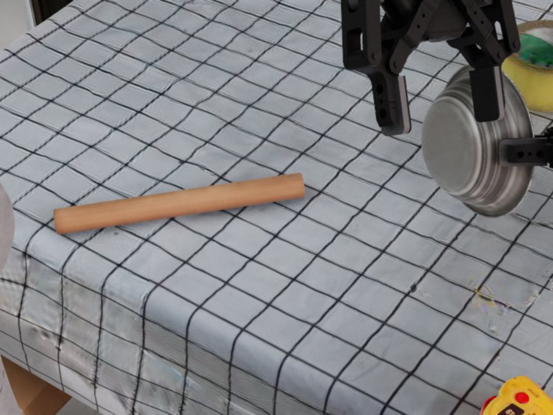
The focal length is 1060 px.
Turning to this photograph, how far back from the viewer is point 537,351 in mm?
889

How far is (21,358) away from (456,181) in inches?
19.55

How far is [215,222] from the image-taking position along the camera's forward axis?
1.016m

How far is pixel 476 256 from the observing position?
97.2 cm

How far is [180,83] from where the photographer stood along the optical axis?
3.899ft

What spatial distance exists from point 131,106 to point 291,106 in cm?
17.5

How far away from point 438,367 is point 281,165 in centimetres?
29.6

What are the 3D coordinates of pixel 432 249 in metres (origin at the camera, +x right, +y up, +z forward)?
(0.144, -0.039, 0.981)

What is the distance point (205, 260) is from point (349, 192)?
16.6 centimetres

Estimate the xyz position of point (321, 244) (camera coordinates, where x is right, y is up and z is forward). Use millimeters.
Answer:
(42, -35, 989)

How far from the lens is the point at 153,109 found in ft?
3.786

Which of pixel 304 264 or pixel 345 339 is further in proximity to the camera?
pixel 304 264

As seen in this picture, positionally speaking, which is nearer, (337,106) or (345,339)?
(345,339)

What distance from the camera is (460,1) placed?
28.07 inches

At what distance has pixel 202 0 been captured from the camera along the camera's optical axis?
1.319 m

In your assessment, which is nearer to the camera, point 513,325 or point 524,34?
point 513,325

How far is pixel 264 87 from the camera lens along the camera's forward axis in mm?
1183

